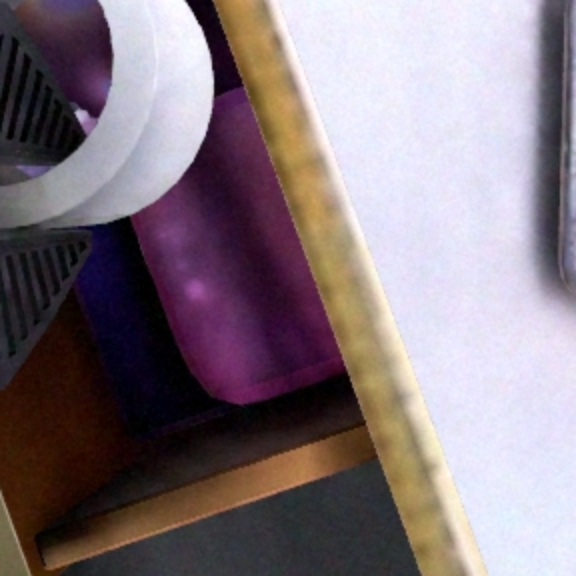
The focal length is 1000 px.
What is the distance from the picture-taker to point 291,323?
34.2cm

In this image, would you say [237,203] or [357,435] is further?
[237,203]

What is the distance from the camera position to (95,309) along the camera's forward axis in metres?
0.394

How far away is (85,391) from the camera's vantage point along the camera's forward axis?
388 mm

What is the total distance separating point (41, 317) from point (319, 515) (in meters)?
0.532

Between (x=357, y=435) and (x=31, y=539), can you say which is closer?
(x=357, y=435)

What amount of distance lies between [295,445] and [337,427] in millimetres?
14

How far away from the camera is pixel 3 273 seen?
17.5cm

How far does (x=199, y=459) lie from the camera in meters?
0.346

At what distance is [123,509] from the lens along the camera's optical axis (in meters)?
0.314

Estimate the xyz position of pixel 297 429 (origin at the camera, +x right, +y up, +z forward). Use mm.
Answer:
(4, -46, 330)

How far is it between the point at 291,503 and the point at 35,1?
415 mm

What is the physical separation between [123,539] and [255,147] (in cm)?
13.1

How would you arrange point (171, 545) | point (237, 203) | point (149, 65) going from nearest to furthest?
point (149, 65) < point (237, 203) < point (171, 545)

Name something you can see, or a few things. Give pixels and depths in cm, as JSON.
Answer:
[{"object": "white tape roll", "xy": [125, 141], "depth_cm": 18.8}]

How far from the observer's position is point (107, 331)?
39.4 cm

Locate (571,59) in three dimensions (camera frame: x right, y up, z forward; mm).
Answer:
(62, 50, 211)

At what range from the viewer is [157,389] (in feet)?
1.286
